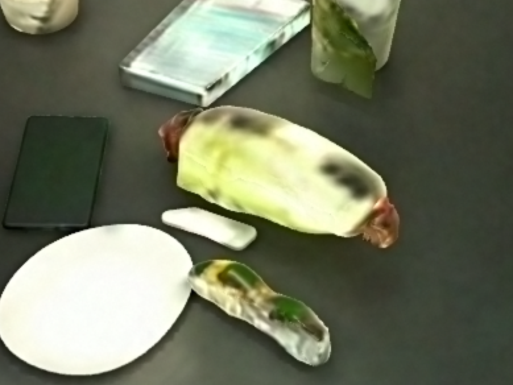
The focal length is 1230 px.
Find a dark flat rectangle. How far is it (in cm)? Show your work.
Position in the image: (75, 156)
Edges: (16, 166), (99, 181)
Size in pixels = sqrt((99 - 16)^2 + (181 - 166)^2) = 84 px
Physical size: about 9.9 cm
Depth = focal length * physical size / size in pixels = 1230 * 9.9 / 84 = 145.0 cm
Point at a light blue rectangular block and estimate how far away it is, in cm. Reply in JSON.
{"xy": [207, 53], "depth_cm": 151.3}
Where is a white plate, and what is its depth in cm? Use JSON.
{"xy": [125, 270], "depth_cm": 131.3}
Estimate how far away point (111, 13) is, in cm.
159.7
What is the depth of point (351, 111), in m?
1.505
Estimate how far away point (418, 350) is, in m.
1.273
